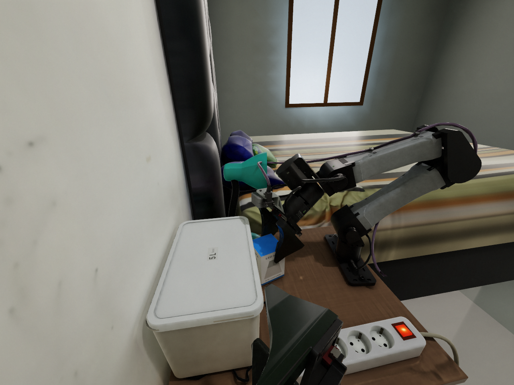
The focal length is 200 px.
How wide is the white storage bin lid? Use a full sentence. Width-wise, the white storage bin lid comes in at 164 mm.
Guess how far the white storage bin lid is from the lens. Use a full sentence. The white storage bin lid appears at a camera distance of 312 mm.
